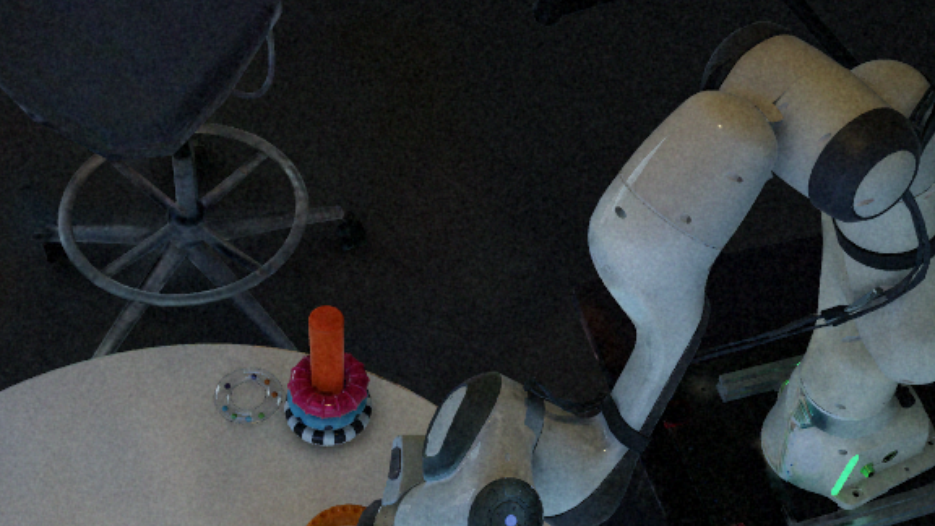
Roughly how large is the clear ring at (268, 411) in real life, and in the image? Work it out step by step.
Real size ≈ 8.4 cm
Edge pixels: (212, 396), (282, 396)
Size in the image = 282 - 212 = 70 px
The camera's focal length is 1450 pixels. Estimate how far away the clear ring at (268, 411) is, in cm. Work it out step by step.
Depth = focal length · real size / size in the image = 1450 · 8.4 / 70 = 174.0 cm
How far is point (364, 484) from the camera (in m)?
1.75
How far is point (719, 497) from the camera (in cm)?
176.1
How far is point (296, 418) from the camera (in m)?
1.75
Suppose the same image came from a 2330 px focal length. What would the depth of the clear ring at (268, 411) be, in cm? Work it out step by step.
Depth = focal length · real size / size in the image = 2330 · 8.4 / 70 = 279.6 cm
